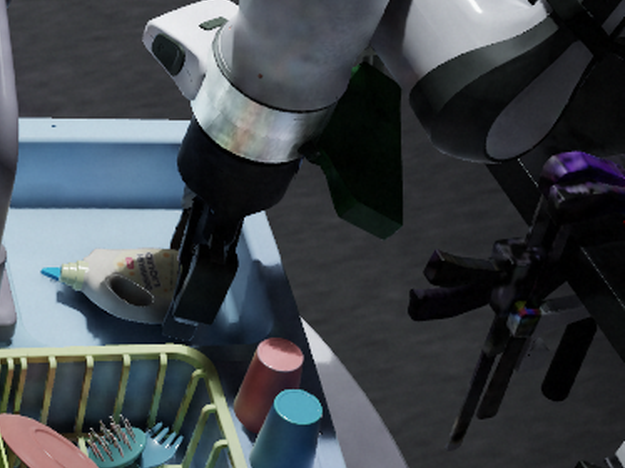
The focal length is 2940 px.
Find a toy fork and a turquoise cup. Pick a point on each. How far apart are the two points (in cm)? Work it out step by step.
Toy fork: pixel (154, 455), depth ~ 190.9 cm
Turquoise cup: pixel (299, 422), depth ~ 180.8 cm
Gap across the image ~ 9.5 cm
Depth gap = 190.9 - 180.8 = 10.1 cm
Straight-line distance = sqrt(gap across the image**2 + depth gap**2) = sqrt(9.5**2 + 10.1**2) = 13.9 cm
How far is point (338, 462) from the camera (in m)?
1.87
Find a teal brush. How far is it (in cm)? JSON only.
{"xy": [117, 443], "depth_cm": 188.2}
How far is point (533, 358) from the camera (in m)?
2.39
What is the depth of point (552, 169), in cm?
227.1
